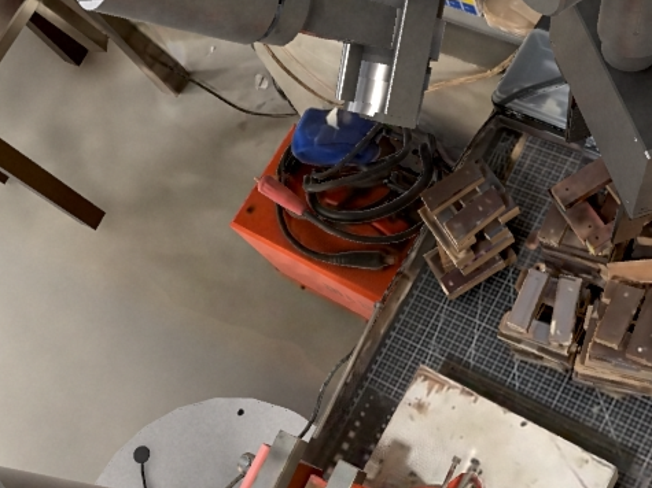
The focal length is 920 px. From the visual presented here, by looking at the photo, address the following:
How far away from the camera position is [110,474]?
149.4 cm

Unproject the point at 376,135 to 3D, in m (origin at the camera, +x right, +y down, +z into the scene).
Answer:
(0.082, -0.168, 1.430)

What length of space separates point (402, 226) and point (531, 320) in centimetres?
59.5

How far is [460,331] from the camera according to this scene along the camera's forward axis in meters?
0.917

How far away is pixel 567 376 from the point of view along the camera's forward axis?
867 mm

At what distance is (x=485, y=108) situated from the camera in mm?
1243

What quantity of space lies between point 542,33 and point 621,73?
14.97 inches

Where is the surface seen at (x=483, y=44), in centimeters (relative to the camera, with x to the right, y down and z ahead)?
(19.9, -24.8, 114.7)

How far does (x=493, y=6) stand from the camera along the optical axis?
1070 mm

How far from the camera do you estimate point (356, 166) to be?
143.3 centimetres

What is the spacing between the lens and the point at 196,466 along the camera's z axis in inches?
57.15

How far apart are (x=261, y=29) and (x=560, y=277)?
1.172ft

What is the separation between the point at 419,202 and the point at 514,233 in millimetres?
491

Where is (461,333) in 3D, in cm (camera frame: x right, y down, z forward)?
(13.8, 9.1, 91.5)

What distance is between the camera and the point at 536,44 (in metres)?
0.956

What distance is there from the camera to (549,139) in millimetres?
951
